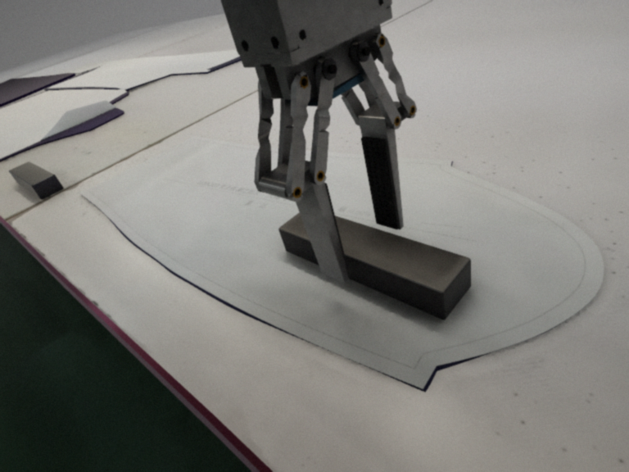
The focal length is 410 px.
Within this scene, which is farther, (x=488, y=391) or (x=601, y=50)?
(x=601, y=50)

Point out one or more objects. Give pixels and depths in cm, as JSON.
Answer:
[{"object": "dark weight bar", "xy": [418, 269], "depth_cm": 26.0}]

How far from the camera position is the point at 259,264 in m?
0.348

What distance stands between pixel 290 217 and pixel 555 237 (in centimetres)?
22.5

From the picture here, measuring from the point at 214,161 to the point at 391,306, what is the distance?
0.376m

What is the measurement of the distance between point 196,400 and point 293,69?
202mm

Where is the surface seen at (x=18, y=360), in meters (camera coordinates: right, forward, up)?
(-1.194, 1.636, -0.500)

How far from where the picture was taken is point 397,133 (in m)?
0.505

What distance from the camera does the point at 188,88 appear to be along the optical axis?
3.346ft

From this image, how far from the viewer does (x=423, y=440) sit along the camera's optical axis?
0.661 ft

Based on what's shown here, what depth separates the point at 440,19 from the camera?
98.3 centimetres

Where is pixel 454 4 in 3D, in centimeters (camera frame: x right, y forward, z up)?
(37.7, 108.9, 62.1)

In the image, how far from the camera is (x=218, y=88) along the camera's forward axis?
0.941 m

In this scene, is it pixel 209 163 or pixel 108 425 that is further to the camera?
pixel 108 425

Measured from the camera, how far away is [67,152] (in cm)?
80.0

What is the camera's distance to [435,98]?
1.867ft

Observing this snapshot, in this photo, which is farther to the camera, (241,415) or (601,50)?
(601,50)

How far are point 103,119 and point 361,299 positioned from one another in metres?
0.903
